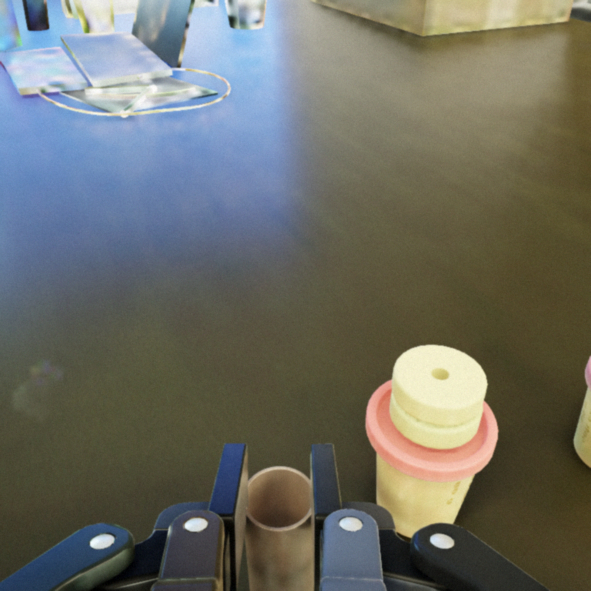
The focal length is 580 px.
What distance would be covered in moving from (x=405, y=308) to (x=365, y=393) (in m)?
0.09

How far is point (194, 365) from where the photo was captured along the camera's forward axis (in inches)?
14.08

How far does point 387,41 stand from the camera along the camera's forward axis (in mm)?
1087

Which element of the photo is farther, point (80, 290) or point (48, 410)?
point (80, 290)

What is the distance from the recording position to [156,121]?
0.72 metres

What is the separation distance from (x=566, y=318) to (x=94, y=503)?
1.040ft

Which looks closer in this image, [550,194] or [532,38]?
[550,194]

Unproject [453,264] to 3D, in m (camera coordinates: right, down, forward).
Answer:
(0.124, -0.024, 0.453)

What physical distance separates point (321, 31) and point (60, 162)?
73.1 cm

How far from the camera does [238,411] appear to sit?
1.071 ft

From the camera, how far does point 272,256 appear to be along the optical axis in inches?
18.18

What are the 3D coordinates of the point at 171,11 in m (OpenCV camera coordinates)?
(-0.201, -0.458, 0.936)

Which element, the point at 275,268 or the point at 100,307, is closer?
the point at 100,307

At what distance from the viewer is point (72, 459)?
0.30 meters

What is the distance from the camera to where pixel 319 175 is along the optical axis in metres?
0.59

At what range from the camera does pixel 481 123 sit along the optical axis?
719mm

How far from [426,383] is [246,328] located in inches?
7.09
